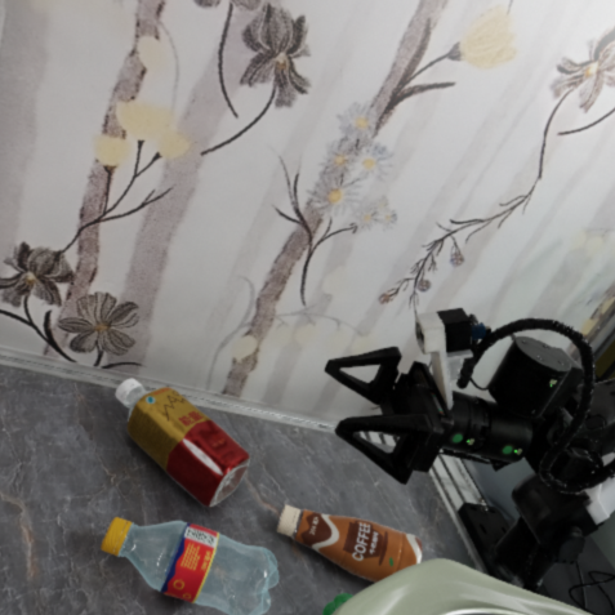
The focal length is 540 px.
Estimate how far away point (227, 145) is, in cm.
66.2
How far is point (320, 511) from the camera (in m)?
0.674
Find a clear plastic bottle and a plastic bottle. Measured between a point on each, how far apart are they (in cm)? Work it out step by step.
Clear plastic bottle: at (209, 560), depth ≈ 47.8 cm
Plastic bottle: at (313, 529), depth ≈ 59.7 cm
Offset across the image ≈ 9.4 cm
Depth offset = 59.7 - 47.8 = 11.9 cm
Straight-line distance = √(offset across the image² + depth offset²) = √(9.4² + 11.9²) = 15.2 cm
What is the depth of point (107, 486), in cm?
56.7
